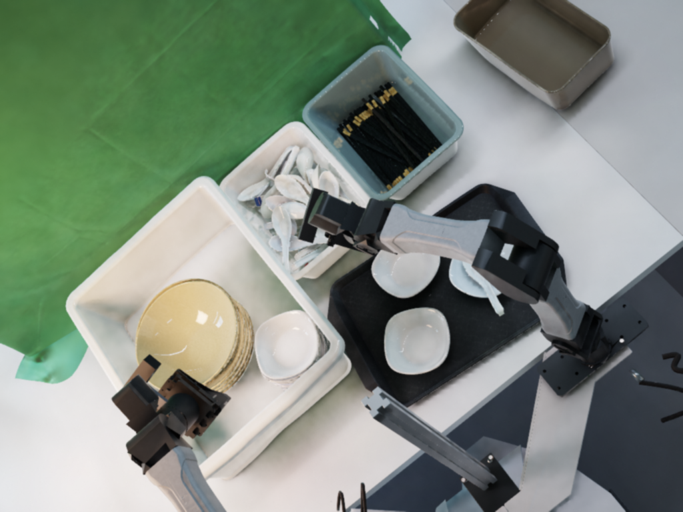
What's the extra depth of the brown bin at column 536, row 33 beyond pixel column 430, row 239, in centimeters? 57 centimeters.
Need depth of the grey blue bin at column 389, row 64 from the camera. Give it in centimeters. Roughly 210 centimeters from the viewpoint.
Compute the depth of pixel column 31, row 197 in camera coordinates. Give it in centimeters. The camera is 191 centimeters from pixel column 31, row 197.
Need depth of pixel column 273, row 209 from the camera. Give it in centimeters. Somewhere near 205 centimeters.
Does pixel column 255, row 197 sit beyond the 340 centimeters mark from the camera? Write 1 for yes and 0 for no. 0
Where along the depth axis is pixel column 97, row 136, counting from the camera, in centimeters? Somewhere near 189 centimeters.
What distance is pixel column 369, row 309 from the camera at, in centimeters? Close to 198 centimeters.
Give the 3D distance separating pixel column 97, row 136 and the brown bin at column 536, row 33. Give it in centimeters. They're about 90 centimeters apart.
